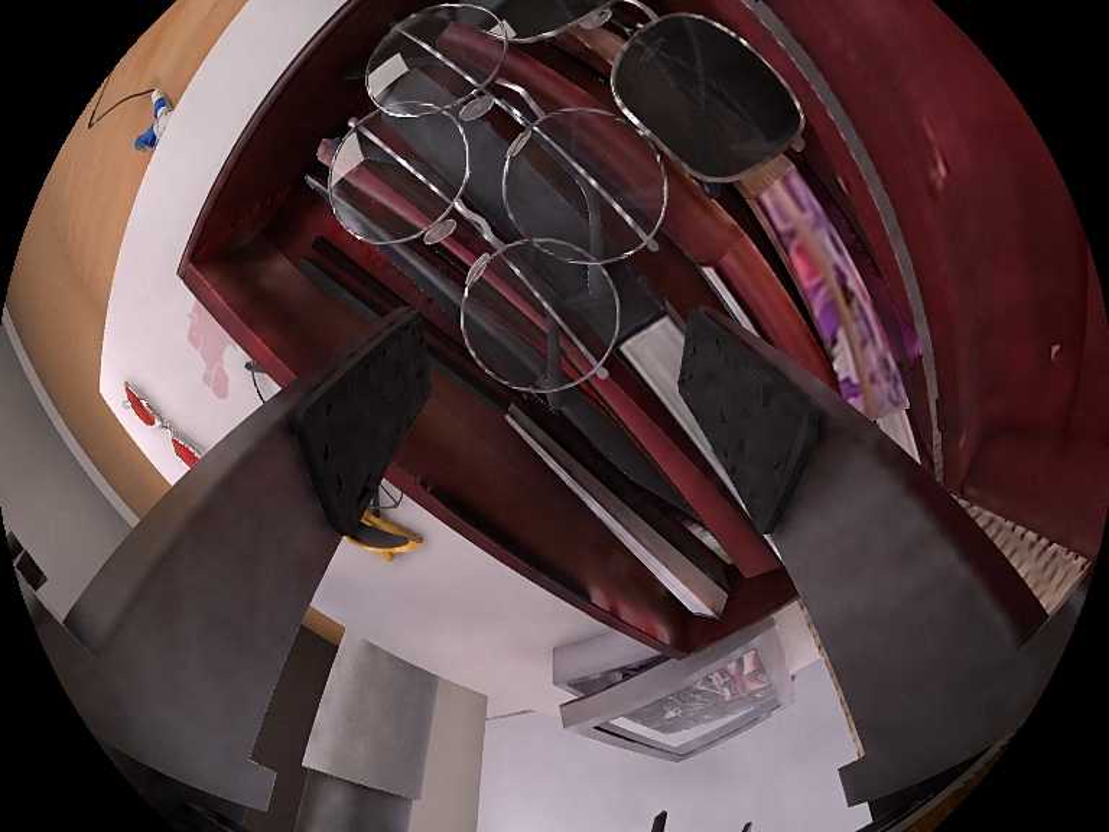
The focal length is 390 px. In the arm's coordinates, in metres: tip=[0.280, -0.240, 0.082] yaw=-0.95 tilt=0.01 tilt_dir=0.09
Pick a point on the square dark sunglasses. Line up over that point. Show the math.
Square dark sunglasses: pixel (682, 75)
Going straight down, the gripper lands at: (554, 314)
Error right in the image ≈ 0.037 m
Error up in the image ≈ 0.079 m
Image right, in the arm's axes = (cos(yaw), sin(yaw)) = (cos(-0.95), sin(-0.95)) = (0.582, -0.813)
Image up, in the arm's axes = (-sin(yaw), cos(yaw)) = (0.813, 0.582)
Move = error right × image right + error up × image up = 0.037 × (0.582, -0.813) + 0.079 × (0.813, 0.582) = (0.086, 0.016) m
Goal = tip + move = (0.280, -0.240) + (0.086, 0.016) = (0.366, -0.224) m
Distance to move = √(0.086² + 0.016²) = 0.087 m
Lined up already (within 0.02 m)? 0.087 ≥ 0.02, so no
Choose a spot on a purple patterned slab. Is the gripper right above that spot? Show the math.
Purple patterned slab: pixel (881, 384)
Going straight down, the gripper lands at: (554, 314)
Error right in the image ≈ 0.131 m
Error up in the image ≈ -0.015 m
Image right, in the arm's axes = (cos(yaw), sin(yaw)) = (cos(-0.95), sin(-0.95)) = (0.582, -0.813)
Image up, in the arm's axes = (-sin(yaw), cos(yaw)) = (0.813, 0.582)
Move = error right × image right + error up × image up = 0.131 × (0.582, -0.813) + (-0.015) × (0.813, 0.582) = (0.064, -0.115) m
Goal = tip + move = (0.280, -0.240) + (0.064, -0.115) = (0.344, -0.355) m
Distance to move = √(0.064² + (-0.115)²) = 0.132 m
Lined up (within 0.02 m)? 0.132 ≥ 0.02, so no
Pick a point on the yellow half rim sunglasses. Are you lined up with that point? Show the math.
Yellow half rim sunglasses: pixel (364, 535)
Going straight down, the gripper lands at: (554, 314)
Error right in the image ≈ -0.128 m
Error up in the image ≈ -0.153 m
Image right, in the arm's axes = (cos(yaw), sin(yaw)) = (cos(-0.95), sin(-0.95)) = (0.582, -0.813)
Image up, in the arm's axes = (-sin(yaw), cos(yaw)) = (0.813, 0.582)
Move = error right × image right + error up × image up = -0.128 × (0.582, -0.813) + (-0.153) × (0.813, 0.582) = (-0.199, 0.015) m
Goal = tip + move = (0.280, -0.240) + (-0.199, 0.015) = (0.081, -0.225) m
Distance to move = √((-0.199)² + 0.015²) = 0.200 m
Lined up (within 0.02 m)? 0.200 ≥ 0.02, so no
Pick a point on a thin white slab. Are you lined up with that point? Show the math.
Thin white slab: pixel (663, 564)
Going straight down, the gripper lands at: (554, 314)
Error right in the image ≈ 0.063 m
Error up in the image ≈ -0.142 m
Image right, in the arm's axes = (cos(yaw), sin(yaw)) = (cos(-0.95), sin(-0.95)) = (0.582, -0.813)
Image up, in the arm's axes = (-sin(yaw), cos(yaw)) = (0.813, 0.582)
Move = error right × image right + error up × image up = 0.063 × (0.582, -0.813) + (-0.142) × (0.813, 0.582) = (-0.079, -0.134) m
Goal = tip + move = (0.280, -0.240) + (-0.079, -0.134) = (0.201, -0.374) m
Distance to move = √((-0.079)² + (-0.134)²) = 0.156 m
Lined up (within 0.02 m)? 0.156 ≥ 0.02, so no
